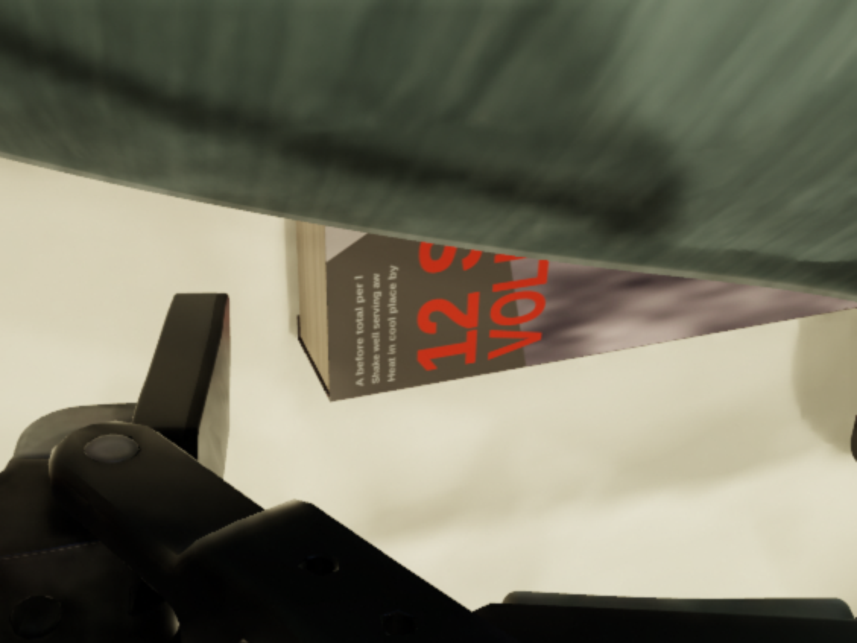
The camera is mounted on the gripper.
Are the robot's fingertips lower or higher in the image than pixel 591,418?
higher

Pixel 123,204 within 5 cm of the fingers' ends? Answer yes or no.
no

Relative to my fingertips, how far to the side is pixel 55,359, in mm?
left: 88

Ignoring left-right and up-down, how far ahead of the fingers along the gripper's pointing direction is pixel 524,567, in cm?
11.4

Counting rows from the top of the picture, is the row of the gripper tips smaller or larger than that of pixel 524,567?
smaller

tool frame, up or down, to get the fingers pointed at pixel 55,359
down

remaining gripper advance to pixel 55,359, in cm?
6.7

